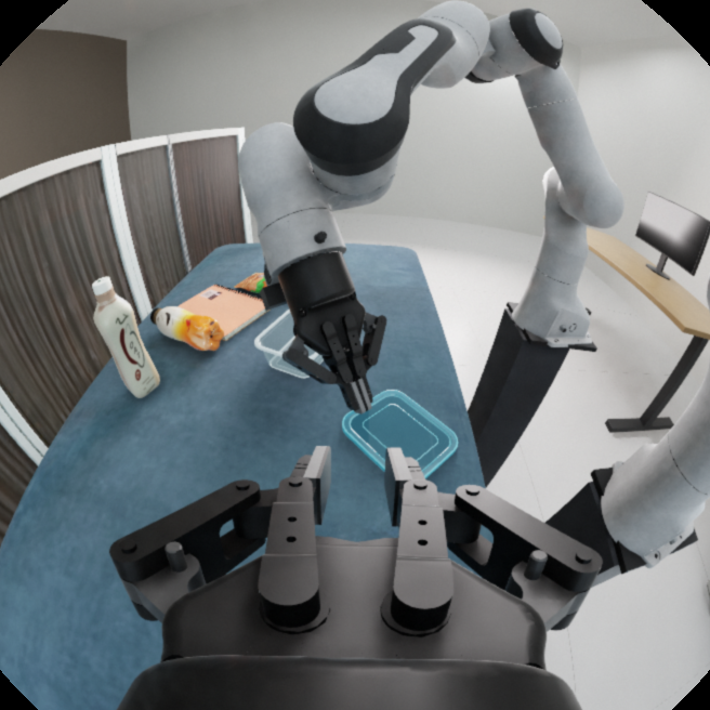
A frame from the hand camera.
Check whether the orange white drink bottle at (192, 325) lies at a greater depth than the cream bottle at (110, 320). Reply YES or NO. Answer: YES.
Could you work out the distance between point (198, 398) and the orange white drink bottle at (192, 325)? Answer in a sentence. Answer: The actual distance between point (198, 398) and the orange white drink bottle at (192, 325) is close to 0.146 meters.
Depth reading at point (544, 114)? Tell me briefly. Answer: Point (544, 114) has a depth from the camera of 0.391 meters.
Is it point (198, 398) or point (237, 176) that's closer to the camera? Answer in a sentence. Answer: Between point (198, 398) and point (237, 176), the lens is nearest to point (198, 398).
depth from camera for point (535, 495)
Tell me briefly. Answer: The camera is separated from point (535, 495) by 1.072 meters.
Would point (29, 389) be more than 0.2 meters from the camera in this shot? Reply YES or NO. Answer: YES.
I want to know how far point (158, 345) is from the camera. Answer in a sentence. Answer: Seen from the camera, point (158, 345) lies at a depth of 0.588 meters.
